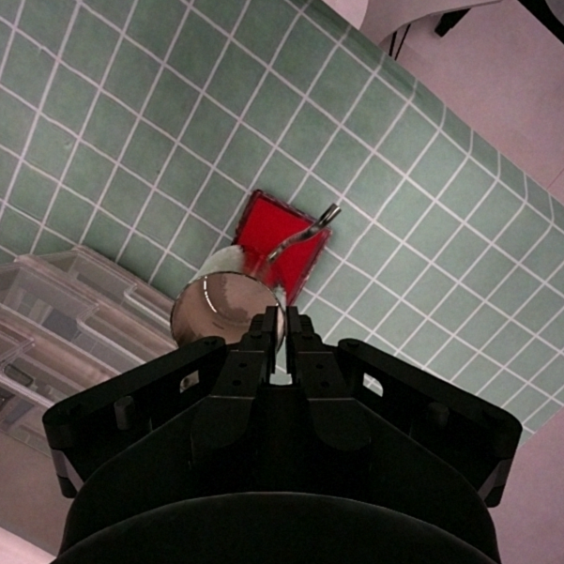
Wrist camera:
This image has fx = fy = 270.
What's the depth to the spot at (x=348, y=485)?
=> 5.4 centimetres, roughly.
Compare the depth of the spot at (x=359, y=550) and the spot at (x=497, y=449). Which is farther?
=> The spot at (x=497, y=449).
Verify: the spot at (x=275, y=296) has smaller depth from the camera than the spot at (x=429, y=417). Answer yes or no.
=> no
